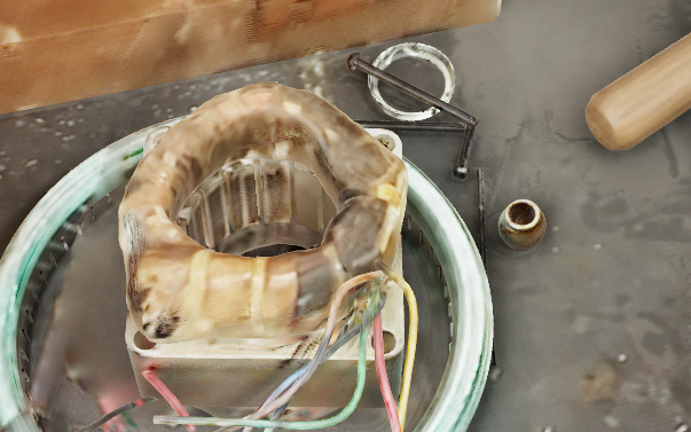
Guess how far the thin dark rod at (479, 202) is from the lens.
54.5 cm or so.
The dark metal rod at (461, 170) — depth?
The dark metal rod at (461, 170) sits about 54.8 cm away.
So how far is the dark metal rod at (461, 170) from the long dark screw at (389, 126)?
Straight line: 3.1 cm.
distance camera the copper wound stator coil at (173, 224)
It's roughly 45.7 cm from the lens.
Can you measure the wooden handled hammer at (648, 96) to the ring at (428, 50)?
My estimate is 8.3 cm.
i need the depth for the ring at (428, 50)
Somewhere near 57.9 cm.
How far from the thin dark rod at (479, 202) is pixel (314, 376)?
Best guess: 10.5 cm.
